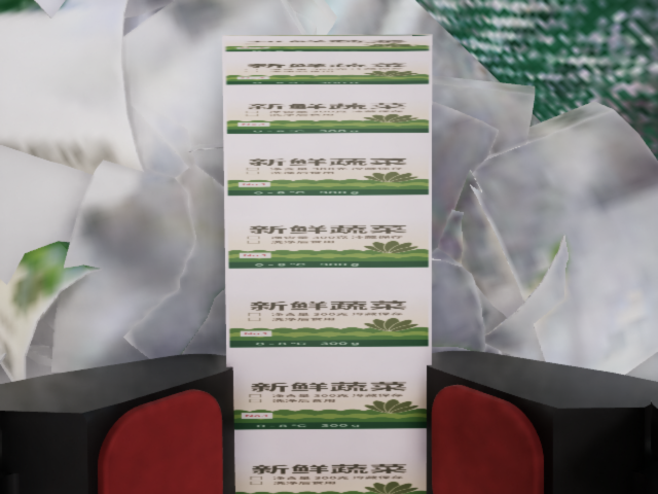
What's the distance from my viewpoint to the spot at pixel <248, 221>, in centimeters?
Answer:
The camera is 12.2 cm from the spot at pixel <248, 221>.
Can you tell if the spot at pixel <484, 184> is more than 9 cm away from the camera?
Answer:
Yep.
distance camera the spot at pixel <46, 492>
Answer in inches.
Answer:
3.6 in.
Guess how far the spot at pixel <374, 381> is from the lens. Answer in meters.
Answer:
Around 0.123 m.
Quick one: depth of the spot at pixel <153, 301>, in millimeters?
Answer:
I'd say 138 mm.
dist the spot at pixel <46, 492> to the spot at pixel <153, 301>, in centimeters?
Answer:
My estimate is 5.6 cm.
